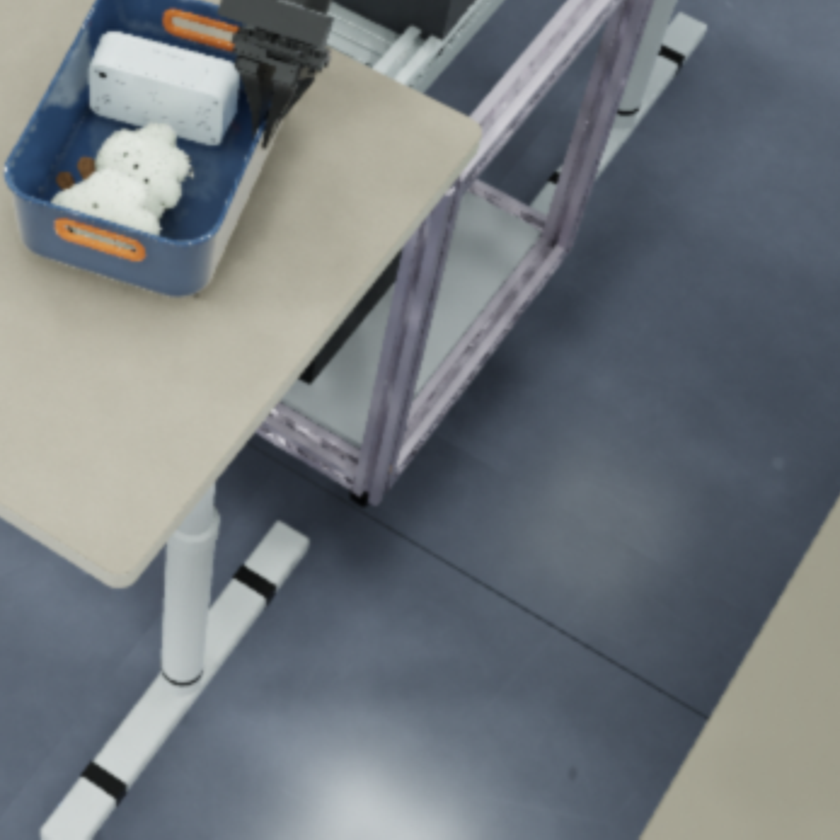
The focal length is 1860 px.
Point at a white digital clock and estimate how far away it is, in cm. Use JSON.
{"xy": [127, 78], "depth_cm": 171.9}
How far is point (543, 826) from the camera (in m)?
2.349
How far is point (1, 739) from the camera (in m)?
2.402
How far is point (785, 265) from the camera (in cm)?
284.5
